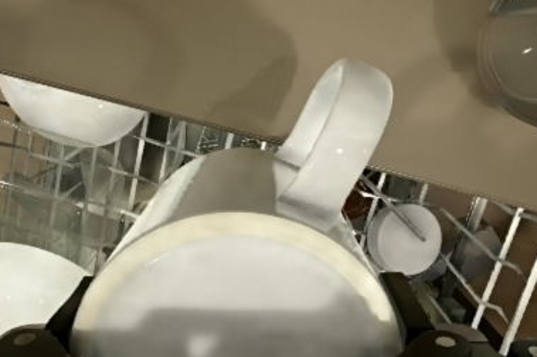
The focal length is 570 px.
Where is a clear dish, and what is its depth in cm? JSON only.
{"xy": [20, 189], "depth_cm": 47.7}
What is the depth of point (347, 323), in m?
0.136
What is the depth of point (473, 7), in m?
0.258
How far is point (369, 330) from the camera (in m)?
0.137
